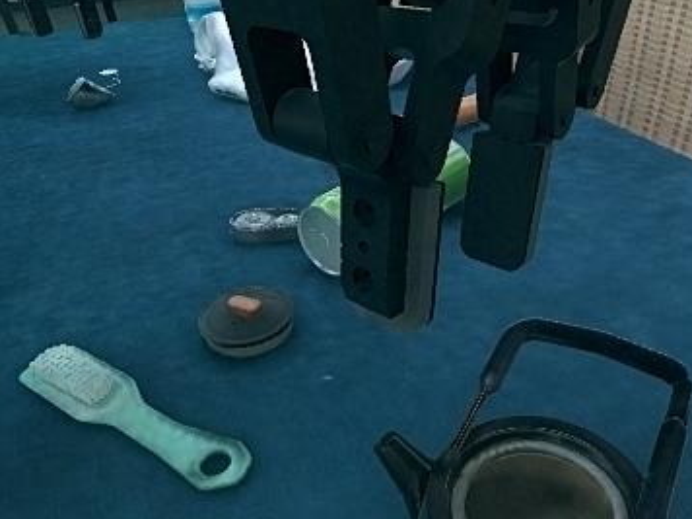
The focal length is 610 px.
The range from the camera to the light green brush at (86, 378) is 34.6 cm.
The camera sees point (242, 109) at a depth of 75.2 cm.
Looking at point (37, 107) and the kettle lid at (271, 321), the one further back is point (37, 107).
